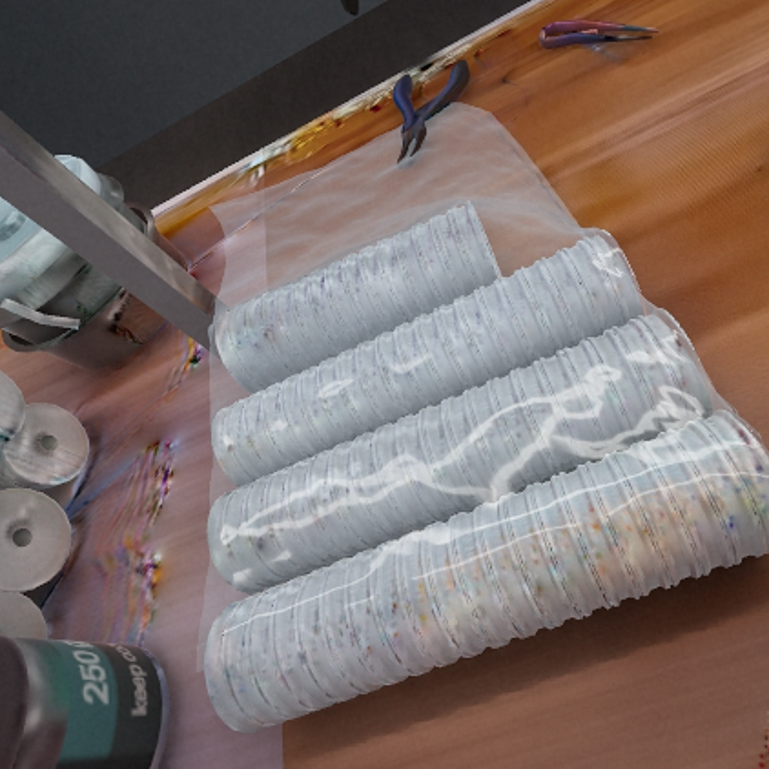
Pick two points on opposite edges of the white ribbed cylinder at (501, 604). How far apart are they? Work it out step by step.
Real size: about 3.2 cm
Edge pixels: (487, 563), (513, 637)
Apparent size = sqrt((513 - 487)^2 + (637 - 563)^2) = 78 px
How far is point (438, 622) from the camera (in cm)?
19.5
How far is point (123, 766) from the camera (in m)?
0.239
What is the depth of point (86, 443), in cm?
39.8
